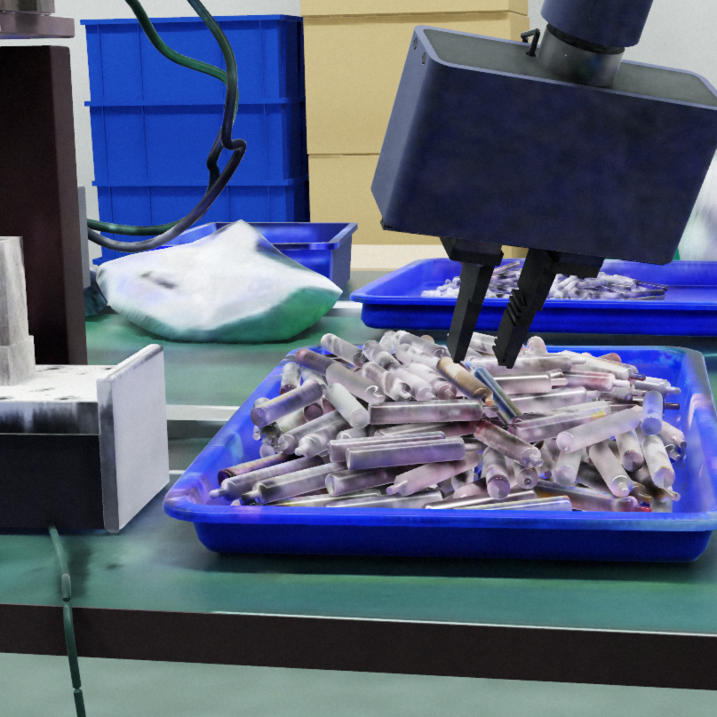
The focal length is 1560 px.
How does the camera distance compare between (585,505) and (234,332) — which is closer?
(585,505)

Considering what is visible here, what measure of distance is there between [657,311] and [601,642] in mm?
633

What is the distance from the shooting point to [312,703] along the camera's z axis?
251.7 centimetres

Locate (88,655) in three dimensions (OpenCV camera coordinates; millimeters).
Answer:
(-115, 126, 668)

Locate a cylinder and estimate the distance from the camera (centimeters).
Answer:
(269, 494), 72.2 centimeters

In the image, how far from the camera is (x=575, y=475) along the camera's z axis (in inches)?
28.86

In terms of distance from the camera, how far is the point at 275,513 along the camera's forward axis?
2.296ft

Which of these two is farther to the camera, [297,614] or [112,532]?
[112,532]

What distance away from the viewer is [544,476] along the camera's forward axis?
783mm

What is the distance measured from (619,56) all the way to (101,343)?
69.5cm

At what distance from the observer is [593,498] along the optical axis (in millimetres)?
724

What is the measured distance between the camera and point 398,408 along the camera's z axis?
770mm

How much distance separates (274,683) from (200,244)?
1.303 m

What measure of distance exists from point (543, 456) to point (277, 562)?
0.153 meters

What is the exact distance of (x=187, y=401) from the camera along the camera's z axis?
3.489 feet

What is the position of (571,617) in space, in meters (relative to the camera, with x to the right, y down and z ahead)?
(0.087, 0.106, 0.636)

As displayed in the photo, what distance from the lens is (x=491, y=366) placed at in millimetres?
860
